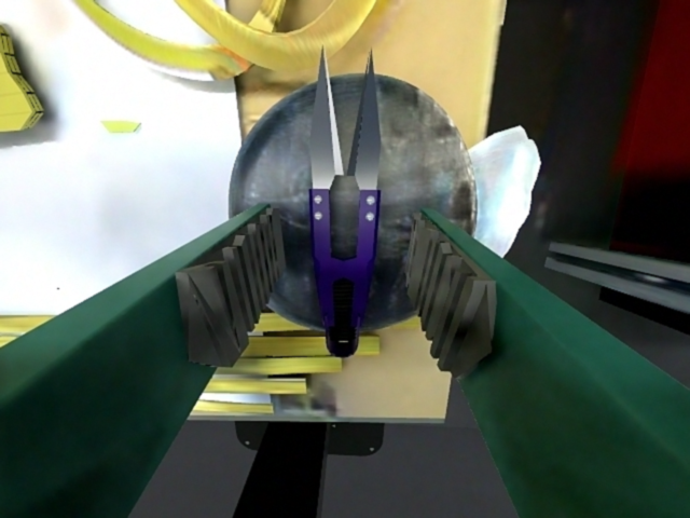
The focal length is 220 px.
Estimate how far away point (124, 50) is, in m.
0.112
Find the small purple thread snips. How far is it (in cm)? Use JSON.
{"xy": [335, 286], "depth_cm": 8.7}
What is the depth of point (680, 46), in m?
0.651
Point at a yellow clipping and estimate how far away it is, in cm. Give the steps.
Pixel: (127, 124)
Edge pixels: (104, 126), (137, 126)
Span in the image = 137 - 104 = 33 px
Physical span ≈ 2.1 cm
Distance from the camera = focal length * physical span / span in the image = 220 * 2.1 / 33 = 14.0 cm
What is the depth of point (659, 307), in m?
0.748
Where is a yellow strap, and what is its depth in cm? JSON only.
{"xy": [244, 386], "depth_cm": 17.7}
